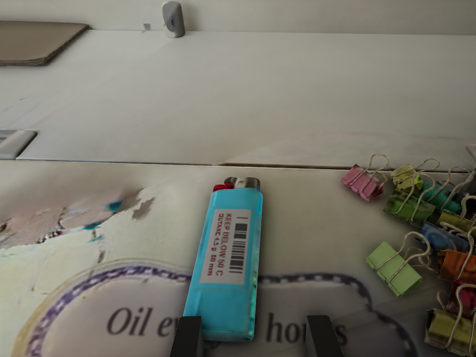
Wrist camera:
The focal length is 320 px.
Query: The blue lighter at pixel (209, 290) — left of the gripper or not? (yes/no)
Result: yes
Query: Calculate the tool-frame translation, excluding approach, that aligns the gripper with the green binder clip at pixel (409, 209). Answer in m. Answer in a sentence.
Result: Aligning the claw with the green binder clip at pixel (409, 209) in the tool frame takes 0.077 meters right and 0.019 meters up.
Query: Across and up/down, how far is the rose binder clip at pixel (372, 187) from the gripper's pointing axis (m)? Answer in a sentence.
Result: Aligning the claw with the rose binder clip at pixel (372, 187) in the gripper's own frame takes 0.063 meters right and 0.025 meters up.
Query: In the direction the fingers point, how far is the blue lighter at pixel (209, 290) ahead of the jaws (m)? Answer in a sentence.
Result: Along the gripper's pointing direction, the blue lighter at pixel (209, 290) lies ahead of the fingertips by 0.013 meters.
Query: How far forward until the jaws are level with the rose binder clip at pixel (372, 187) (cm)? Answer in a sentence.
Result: Projected onto the approach axis, the distance from the fingertips to the rose binder clip at pixel (372, 187) comes to 7.0 centimeters.
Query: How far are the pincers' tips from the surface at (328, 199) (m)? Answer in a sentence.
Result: The Euclidean distance from the gripper fingertips to the surface at (328, 199) is 0.084 meters.
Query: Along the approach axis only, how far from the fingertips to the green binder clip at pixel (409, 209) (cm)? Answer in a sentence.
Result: The green binder clip at pixel (409, 209) lies ahead of the gripper tips, along the gripper axis, by 5.6 centimeters.
